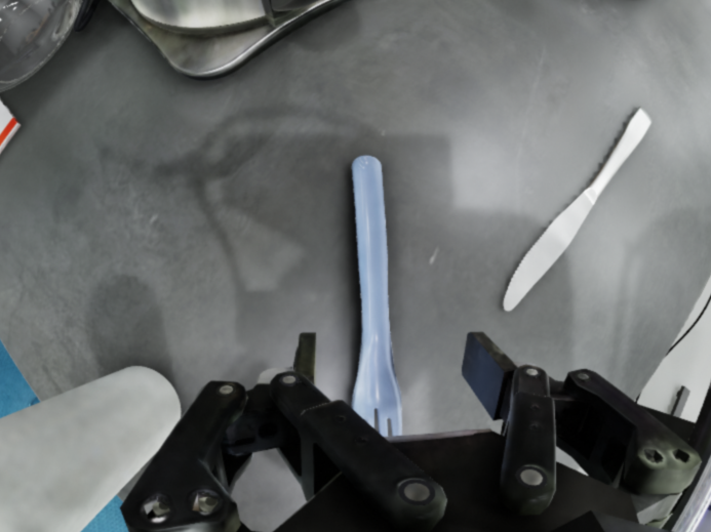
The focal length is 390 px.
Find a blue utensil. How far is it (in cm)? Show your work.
Position in the image: (383, 385)
Edge pixels: (366, 155), (376, 409)
Size in the image = √((376 - 366)² + (409 - 155)²) = 254 px
Physical size ≈ 14.5 cm
Depth = focal length × physical size / size in the image = 390 × 14.5 / 254 = 22.3 cm
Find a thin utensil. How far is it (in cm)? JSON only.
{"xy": [573, 214], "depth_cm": 21.3}
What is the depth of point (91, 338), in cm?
21.3
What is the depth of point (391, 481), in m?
0.07
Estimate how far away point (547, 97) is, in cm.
21.8
